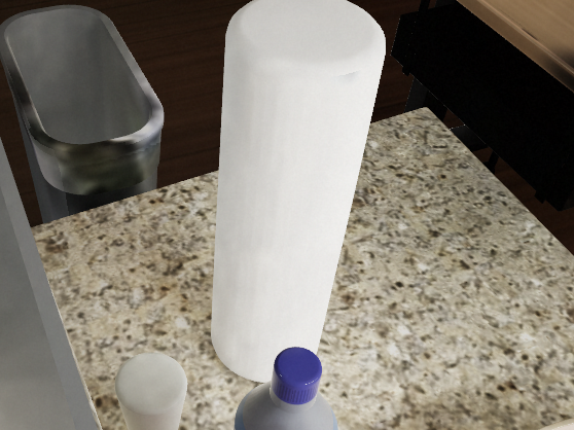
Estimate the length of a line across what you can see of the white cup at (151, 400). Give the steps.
Real size ≈ 4.8 cm
Edges: (121, 411), (187, 389)
Size in pixels = sqrt((187 - 121)^2 + (411 - 389)^2) = 70 px
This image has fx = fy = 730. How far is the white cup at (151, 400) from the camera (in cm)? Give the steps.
Depth = focal length * real size / size in pixels = 730 * 4.8 / 70 = 50.1 cm
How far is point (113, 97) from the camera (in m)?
1.094
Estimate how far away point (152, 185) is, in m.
0.976
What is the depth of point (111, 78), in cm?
107.8
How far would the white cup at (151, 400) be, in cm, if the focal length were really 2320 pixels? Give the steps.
Depth = focal length * real size / size in pixels = 2320 * 4.8 / 70 = 159.1 cm
